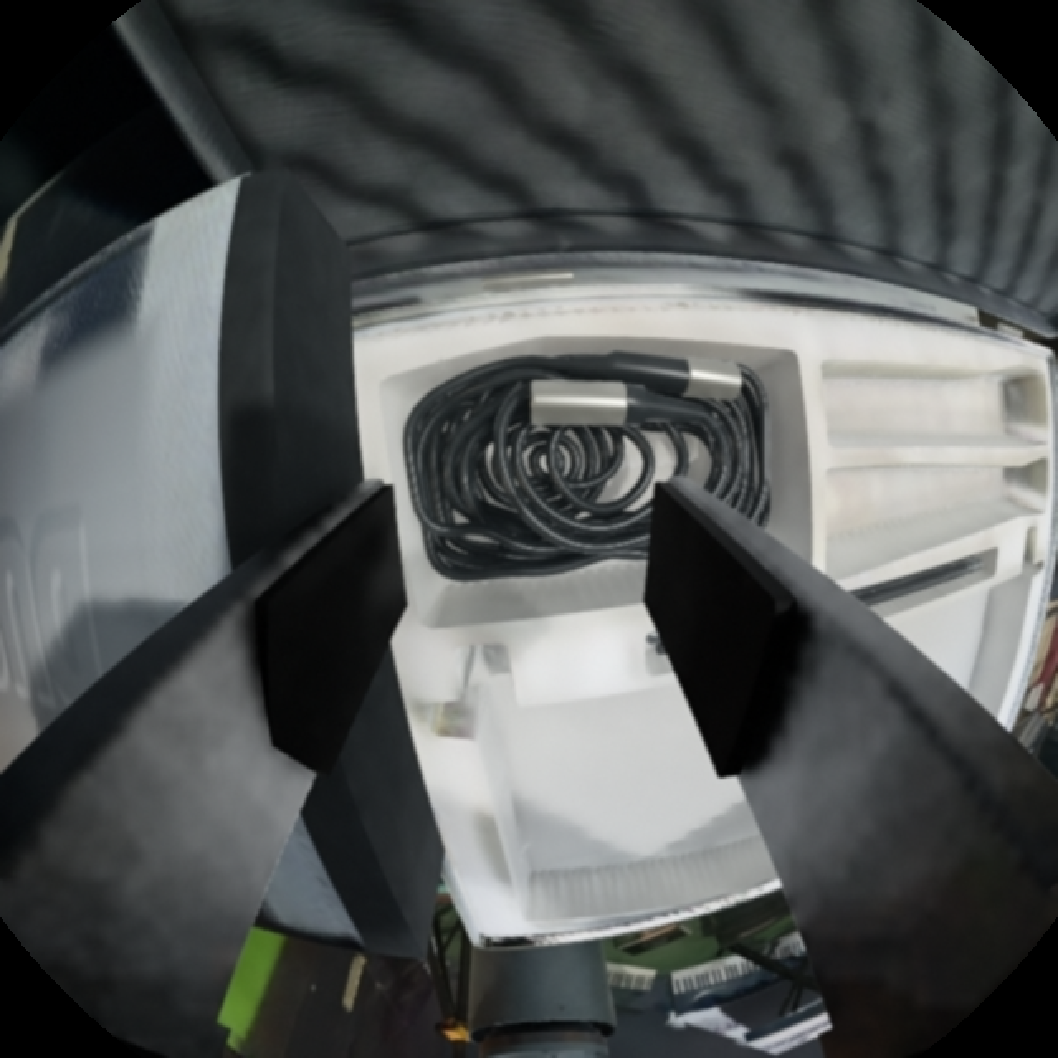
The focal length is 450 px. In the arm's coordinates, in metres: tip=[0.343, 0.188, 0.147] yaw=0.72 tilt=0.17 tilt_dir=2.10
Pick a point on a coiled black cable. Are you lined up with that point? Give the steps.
Coiled black cable: pixel (670, 407)
Spot straight below the gripper: (520, 497)
Gap right in the picture: about 0.061 m
Gap up in the picture: about 0.037 m
Picture right, in the arm's axes = (cos(yaw), sin(yaw)) = (cos(0.72), sin(0.72)) = (0.752, 0.659)
Picture up, in the arm's axes = (-sin(yaw), cos(yaw)) = (-0.659, 0.752)
Move = gap right * picture right + gap up * picture up = 0.061 * (0.752, 0.659) + 0.037 * (-0.659, 0.752) = (0.021, 0.068) m
Goal = tip + move = (0.343, 0.188) + (0.021, 0.068) = (0.364, 0.256) m
Distance to move = sqrt(0.021^2 + 0.068^2) = 0.071 m
Lined up (within 0.02 m)? 0.071 >= 0.02, so no
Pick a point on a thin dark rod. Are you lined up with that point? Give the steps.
Thin dark rod: pixel (905, 587)
Spot straight below the gripper: (520, 497)
Gap right in the picture: about 0.229 m
Gap up in the picture: about -0.052 m
Picture right, in the arm's axes = (cos(yaw), sin(yaw)) = (cos(0.72), sin(0.72)) = (0.752, 0.659)
Picture up, in the arm's axes = (-sin(yaw), cos(yaw)) = (-0.659, 0.752)
Move = gap right * picture right + gap up * picture up = 0.229 * (0.752, 0.659) + (-0.052) * (-0.659, 0.752) = (0.206, 0.112) m
Goal = tip + move = (0.343, 0.188) + (0.206, 0.112) = (0.549, 0.300) m
Distance to move = sqrt(0.206^2 + 0.112^2) = 0.234 m
Lined up (within 0.02 m)? 0.234 >= 0.02, so no
